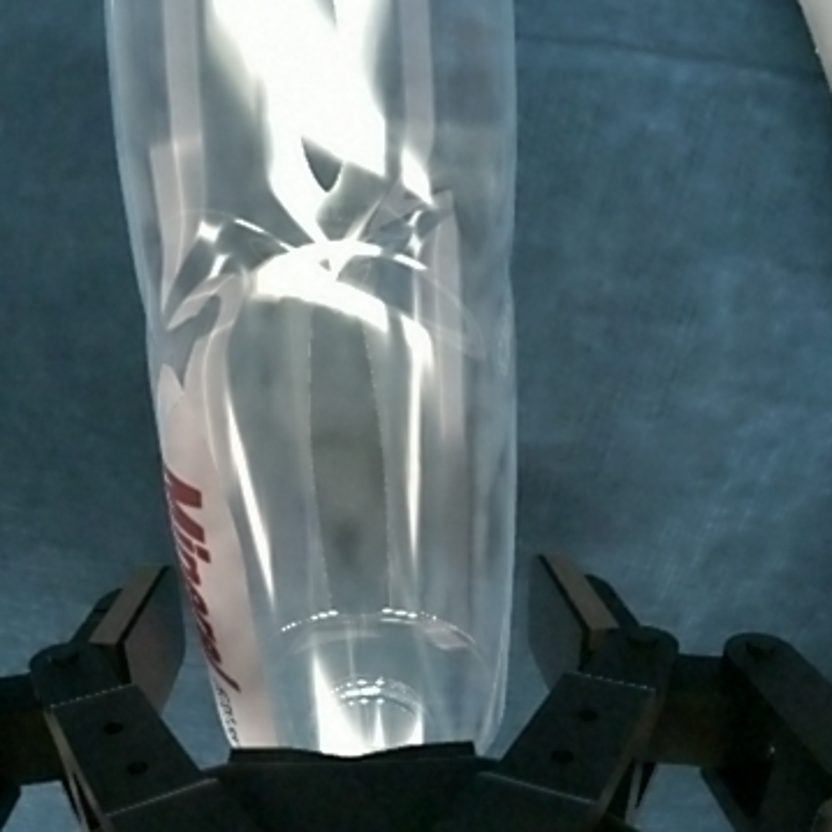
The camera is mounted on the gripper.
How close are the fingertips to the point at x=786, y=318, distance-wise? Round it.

About 12 cm

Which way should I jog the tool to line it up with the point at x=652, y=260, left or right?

Right

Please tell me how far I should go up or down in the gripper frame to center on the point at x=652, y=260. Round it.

Up by 7 cm

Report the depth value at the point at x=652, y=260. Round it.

About 15 cm

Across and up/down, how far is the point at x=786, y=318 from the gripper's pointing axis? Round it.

Right by 10 cm, up by 6 cm

